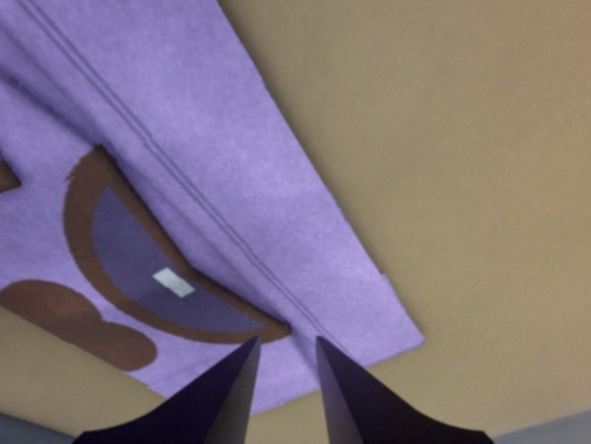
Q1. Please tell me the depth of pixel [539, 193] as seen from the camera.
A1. 18.1 cm

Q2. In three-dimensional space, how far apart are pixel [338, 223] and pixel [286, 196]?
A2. 3.5 cm

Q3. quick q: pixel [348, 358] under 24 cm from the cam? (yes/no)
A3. Yes

